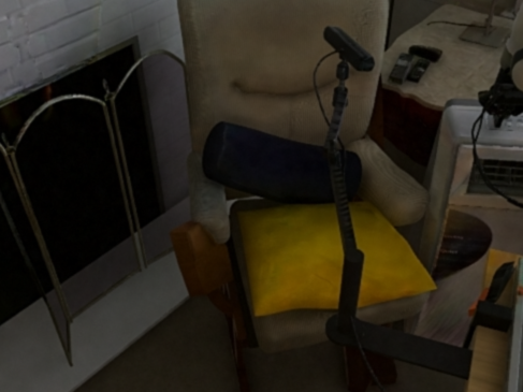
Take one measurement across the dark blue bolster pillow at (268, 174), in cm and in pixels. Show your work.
Actual size ≈ 17.5 cm
Endpoints: (263, 198), (278, 136)
Apparent size = √((278 - 263)² + (198 - 136)²) = 64 px
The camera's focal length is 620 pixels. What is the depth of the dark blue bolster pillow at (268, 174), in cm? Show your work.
Depth = focal length · actual size / apparent size = 620 · 17.5 / 64 = 169.5 cm
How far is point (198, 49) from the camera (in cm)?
167.7
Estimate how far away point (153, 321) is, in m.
2.11
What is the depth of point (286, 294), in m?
1.43
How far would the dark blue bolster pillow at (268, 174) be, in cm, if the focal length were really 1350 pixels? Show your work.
Depth = focal length · actual size / apparent size = 1350 · 17.5 / 64 = 369.1 cm
